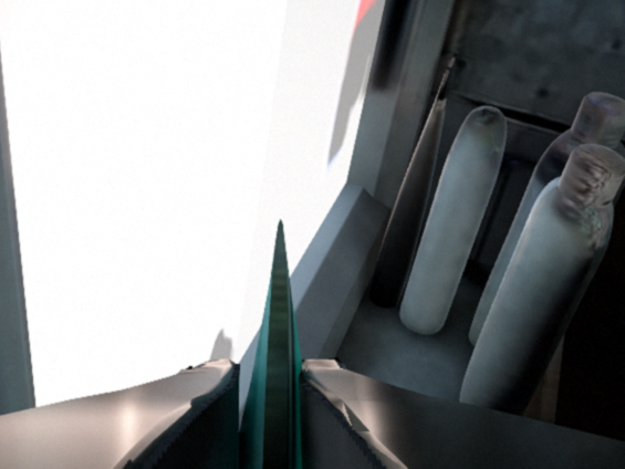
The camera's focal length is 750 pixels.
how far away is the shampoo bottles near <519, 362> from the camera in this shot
46.1 centimetres.
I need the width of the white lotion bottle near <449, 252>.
3.4 centimetres.
